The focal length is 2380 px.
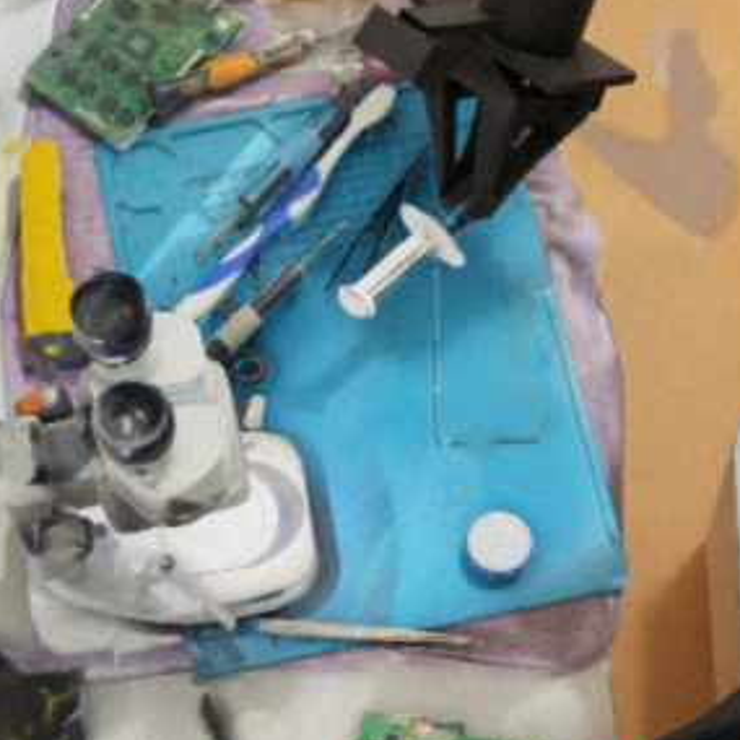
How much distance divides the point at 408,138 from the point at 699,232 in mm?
913

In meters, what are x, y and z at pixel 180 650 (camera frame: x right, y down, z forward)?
(-0.098, 0.145, 1.223)

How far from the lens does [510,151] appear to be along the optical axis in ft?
4.148

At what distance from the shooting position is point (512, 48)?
1.188 m

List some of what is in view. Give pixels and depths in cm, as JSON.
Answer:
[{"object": "syringe", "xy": [359, 297], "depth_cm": 122.7}, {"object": "white stereo microscope", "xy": [157, 447], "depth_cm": 102.9}]

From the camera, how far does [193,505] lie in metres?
1.082

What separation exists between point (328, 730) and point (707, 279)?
3.533 ft

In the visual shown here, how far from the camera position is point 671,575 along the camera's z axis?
81.57 inches

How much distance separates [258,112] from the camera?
4.462 ft

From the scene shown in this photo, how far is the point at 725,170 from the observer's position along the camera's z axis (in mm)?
2246

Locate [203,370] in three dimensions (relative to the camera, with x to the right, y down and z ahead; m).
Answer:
(-0.076, 0.000, 1.086)

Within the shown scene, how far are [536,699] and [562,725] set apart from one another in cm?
1.9

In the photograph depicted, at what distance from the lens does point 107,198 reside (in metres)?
1.338

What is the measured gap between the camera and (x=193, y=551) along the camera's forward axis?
122.0cm

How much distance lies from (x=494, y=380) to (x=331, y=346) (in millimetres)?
91
